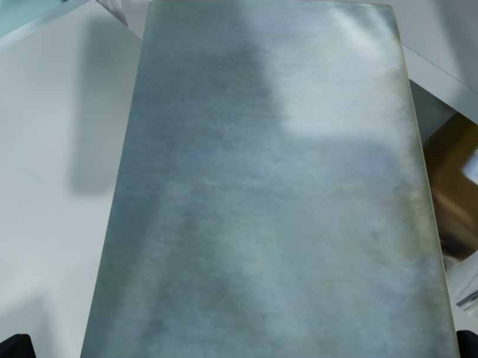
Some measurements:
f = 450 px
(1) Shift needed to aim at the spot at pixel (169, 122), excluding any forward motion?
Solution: 0.022 m to the left, 0.043 m up
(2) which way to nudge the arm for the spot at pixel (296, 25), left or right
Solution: Right
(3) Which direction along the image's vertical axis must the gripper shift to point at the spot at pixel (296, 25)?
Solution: Up
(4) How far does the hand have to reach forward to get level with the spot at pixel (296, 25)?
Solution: 0.074 m
